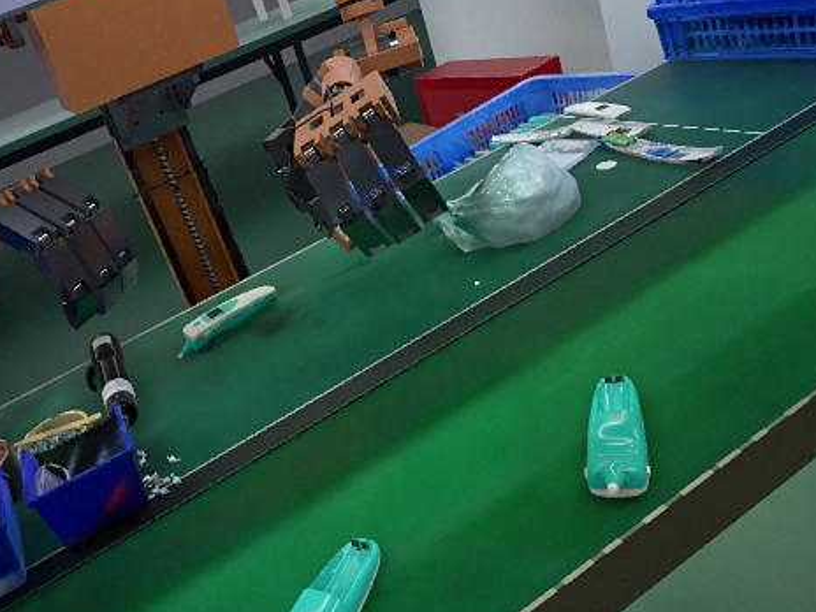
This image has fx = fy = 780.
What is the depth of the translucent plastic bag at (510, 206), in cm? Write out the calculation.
Physical size ~ 16.3 cm
Edges: (460, 247), (559, 167)
Size in pixels = sqrt((559 - 460)**2 + (247 - 167)**2) = 127 px
Depth = focal length * physical size / size in pixels = 780 * 16.3 / 127 = 100.1 cm
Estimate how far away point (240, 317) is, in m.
0.987
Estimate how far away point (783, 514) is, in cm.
49.7
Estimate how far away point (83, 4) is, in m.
1.195
